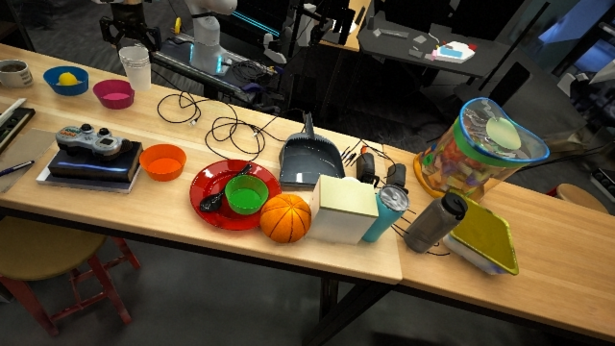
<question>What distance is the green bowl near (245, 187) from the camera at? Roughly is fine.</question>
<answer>~0.86 m</answer>
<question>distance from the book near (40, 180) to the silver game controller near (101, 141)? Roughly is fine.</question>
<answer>~0.17 m</answer>
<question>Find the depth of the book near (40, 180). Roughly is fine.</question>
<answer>~0.71 m</answer>
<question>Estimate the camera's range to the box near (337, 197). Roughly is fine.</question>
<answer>~0.73 m</answer>
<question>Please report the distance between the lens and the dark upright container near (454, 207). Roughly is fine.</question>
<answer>~0.74 m</answer>
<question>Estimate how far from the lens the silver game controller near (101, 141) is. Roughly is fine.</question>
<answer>~0.71 m</answer>
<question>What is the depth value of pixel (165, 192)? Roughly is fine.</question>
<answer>~0.79 m</answer>
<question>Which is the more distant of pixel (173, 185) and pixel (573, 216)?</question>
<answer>pixel (573, 216)</answer>
